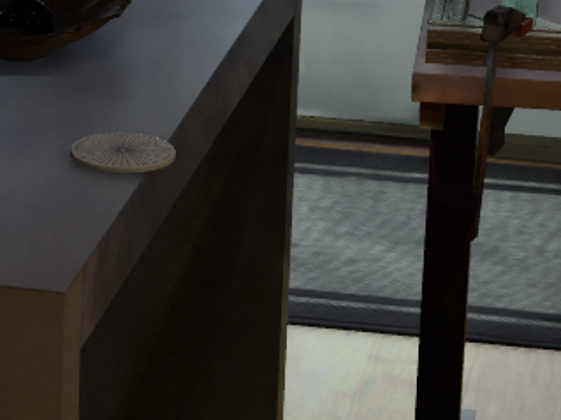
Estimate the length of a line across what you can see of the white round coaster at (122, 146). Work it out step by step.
Real size ≈ 10.4 cm
Edges: (70, 152), (175, 152)
Size in pixels = 175 − 70 = 105 px
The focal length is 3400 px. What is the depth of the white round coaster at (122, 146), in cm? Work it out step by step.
Distance = focal length × real size / size in pixels = 3400 × 10.4 / 105 = 336.8 cm
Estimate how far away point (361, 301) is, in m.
5.030
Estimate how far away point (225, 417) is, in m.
4.334
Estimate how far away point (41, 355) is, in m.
3.071
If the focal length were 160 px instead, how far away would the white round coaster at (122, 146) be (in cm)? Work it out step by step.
Distance = focal length × real size / size in pixels = 160 × 10.4 / 105 = 15.8 cm
